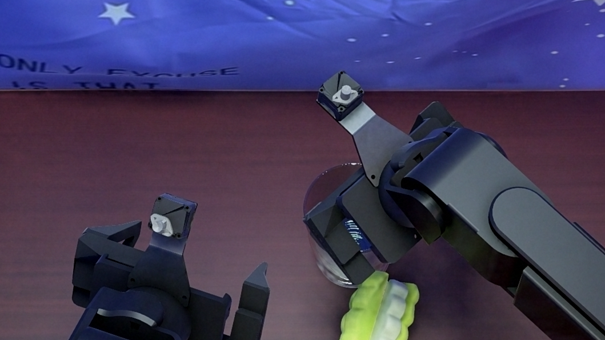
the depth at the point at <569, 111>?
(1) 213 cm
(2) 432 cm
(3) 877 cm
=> 1
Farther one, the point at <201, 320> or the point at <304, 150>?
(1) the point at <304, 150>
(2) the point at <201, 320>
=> 1
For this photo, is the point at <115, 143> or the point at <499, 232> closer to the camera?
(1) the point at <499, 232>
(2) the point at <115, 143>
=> 1
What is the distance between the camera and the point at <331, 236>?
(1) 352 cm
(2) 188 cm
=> 2
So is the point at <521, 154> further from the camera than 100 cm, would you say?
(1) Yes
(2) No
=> 1
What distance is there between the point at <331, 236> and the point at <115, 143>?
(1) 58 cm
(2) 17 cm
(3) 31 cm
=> 3
